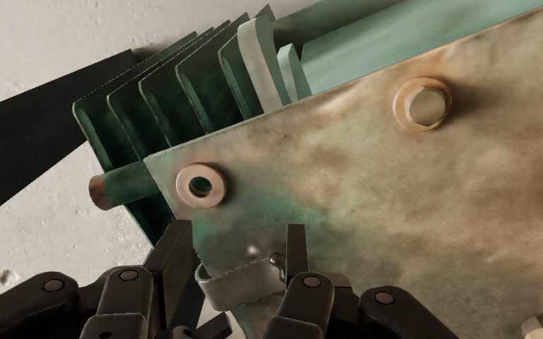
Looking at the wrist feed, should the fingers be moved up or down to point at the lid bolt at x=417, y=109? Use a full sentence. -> To face the lid bolt at x=417, y=109 head-on, the arm should shift in its camera frame up.
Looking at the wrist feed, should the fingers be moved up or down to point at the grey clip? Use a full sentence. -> To face the grey clip head-on, the arm should shift in its camera frame down.
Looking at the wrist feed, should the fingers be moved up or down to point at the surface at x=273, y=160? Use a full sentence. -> To face the surface at x=273, y=160 head-on, the arm should shift in its camera frame up.
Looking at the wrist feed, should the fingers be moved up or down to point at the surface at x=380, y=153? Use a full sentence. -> To face the surface at x=380, y=153 head-on, the arm should shift in its camera frame up.
